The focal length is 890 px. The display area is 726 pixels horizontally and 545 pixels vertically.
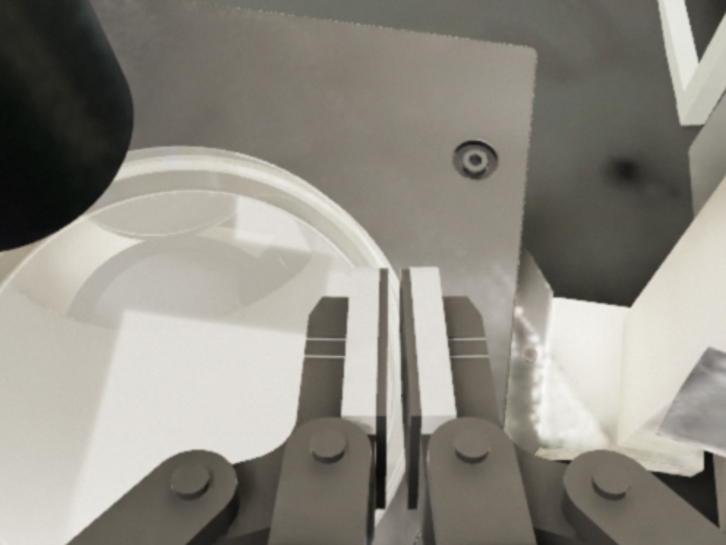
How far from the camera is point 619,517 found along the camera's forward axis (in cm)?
11.4

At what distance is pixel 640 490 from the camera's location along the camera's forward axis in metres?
0.117

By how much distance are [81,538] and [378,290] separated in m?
0.062

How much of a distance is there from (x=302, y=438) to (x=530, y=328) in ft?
0.388

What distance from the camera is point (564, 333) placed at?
0.753 feet

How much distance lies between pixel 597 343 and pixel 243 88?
4.64 inches

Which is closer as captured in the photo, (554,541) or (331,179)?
(554,541)

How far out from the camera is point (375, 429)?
0.131 meters

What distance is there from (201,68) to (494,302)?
0.105m

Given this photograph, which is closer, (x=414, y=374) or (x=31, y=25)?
(x=31, y=25)

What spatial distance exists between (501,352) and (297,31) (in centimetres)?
10.9

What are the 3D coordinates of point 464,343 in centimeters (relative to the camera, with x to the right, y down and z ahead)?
(1.7, 1.2, 14.6)

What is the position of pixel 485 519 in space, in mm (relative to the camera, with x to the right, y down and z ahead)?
(16, 31, 114)

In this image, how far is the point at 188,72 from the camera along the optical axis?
0.248 metres

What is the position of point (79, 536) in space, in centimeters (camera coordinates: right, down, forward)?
(-3.6, 3.3, 11.3)

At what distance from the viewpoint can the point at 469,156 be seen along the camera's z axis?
0.774 ft

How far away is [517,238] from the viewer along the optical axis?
22.6 centimetres

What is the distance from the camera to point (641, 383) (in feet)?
0.659

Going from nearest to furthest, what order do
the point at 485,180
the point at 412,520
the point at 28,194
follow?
the point at 28,194
the point at 412,520
the point at 485,180

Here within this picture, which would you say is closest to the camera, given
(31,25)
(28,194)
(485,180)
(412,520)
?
(31,25)

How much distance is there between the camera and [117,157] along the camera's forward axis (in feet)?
0.469
